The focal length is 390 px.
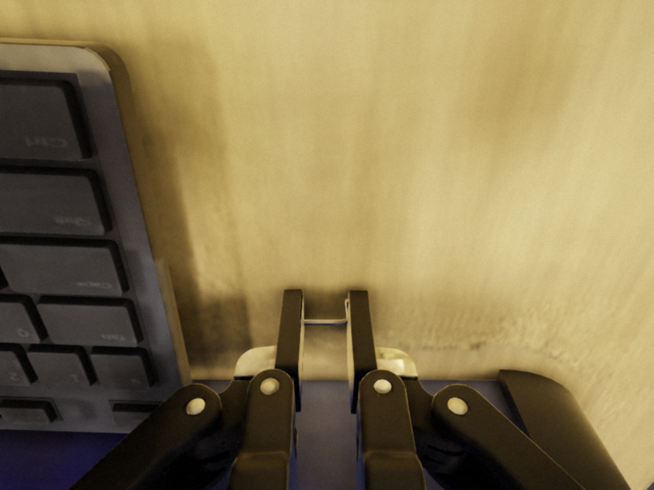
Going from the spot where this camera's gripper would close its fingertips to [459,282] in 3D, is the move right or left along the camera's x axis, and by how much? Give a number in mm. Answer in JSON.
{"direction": "right", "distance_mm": 48}

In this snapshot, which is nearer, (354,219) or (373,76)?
(373,76)

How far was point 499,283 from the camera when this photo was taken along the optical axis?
140 mm

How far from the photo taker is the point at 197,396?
10.0cm

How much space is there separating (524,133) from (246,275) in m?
0.100

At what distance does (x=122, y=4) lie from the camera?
0.095 m

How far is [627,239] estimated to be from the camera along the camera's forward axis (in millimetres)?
130

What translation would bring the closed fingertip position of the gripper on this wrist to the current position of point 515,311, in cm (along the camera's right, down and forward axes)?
(7.2, 0.1, 0.1)

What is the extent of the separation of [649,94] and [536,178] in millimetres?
34

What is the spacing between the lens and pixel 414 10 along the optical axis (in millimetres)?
95

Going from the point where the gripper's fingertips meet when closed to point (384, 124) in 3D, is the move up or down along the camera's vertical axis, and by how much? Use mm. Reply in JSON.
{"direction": "up", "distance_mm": 59}

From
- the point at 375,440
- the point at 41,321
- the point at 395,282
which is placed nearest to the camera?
the point at 375,440

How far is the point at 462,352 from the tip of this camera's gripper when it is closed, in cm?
6.1

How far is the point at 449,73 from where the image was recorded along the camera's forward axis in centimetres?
10.3

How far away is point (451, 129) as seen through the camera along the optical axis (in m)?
0.111

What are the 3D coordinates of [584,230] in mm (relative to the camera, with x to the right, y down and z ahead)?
(85, -5, 128)

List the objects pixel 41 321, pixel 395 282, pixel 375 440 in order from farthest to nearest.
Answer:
pixel 395 282 > pixel 41 321 > pixel 375 440

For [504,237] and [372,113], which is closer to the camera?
[372,113]

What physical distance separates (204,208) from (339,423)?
0.316ft

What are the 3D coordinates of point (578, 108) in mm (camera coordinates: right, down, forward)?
(70, -38, 107)

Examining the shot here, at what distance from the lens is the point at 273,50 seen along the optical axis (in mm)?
100

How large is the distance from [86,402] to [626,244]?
0.627 feet

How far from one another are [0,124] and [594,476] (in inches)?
7.73

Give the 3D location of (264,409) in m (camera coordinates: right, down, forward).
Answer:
(-0.016, 0.041, 0.096)

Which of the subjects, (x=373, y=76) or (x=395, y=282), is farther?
(x=395, y=282)

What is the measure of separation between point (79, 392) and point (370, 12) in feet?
0.479

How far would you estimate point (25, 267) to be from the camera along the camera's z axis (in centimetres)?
10.0
